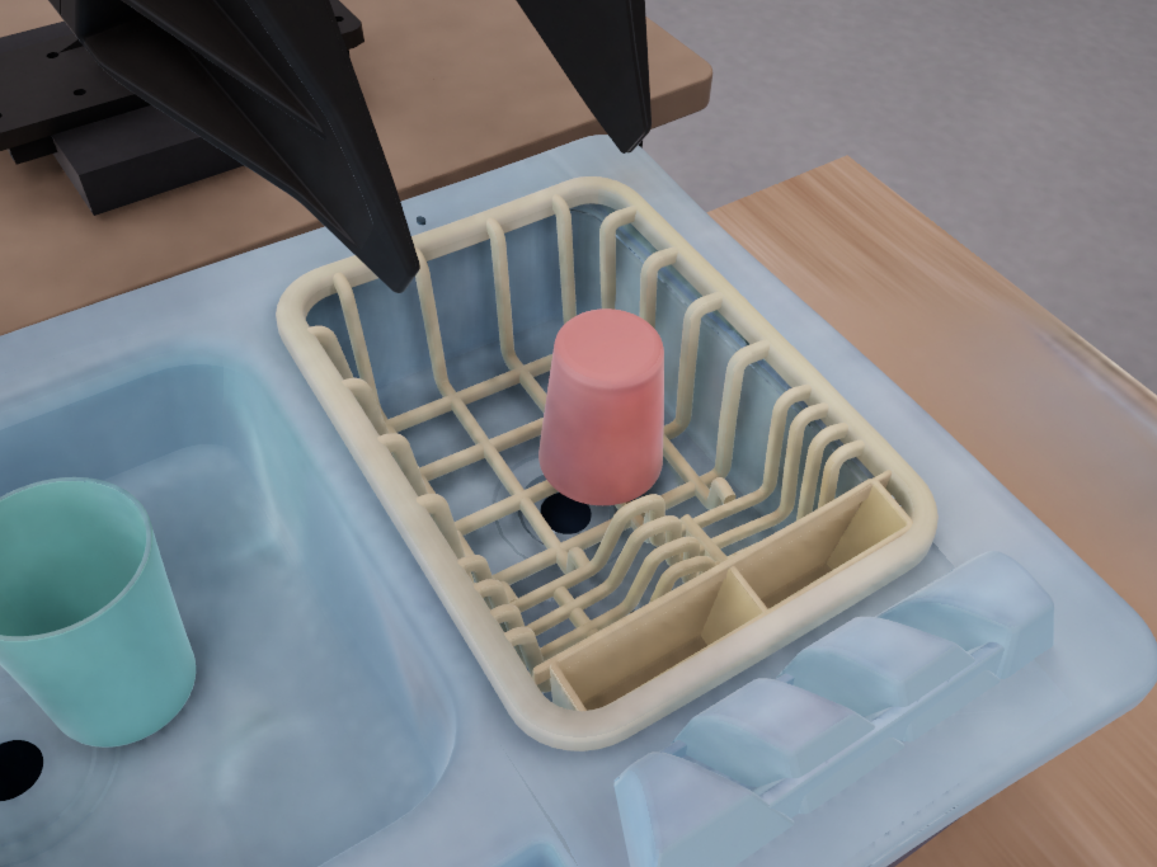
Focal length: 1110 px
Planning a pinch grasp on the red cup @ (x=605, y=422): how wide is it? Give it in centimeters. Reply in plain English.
The estimated width of the red cup @ (x=605, y=422) is 3.8 centimetres.
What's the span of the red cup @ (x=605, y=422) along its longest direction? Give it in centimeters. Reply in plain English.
Physically, the red cup @ (x=605, y=422) is about 6.4 centimetres in length.
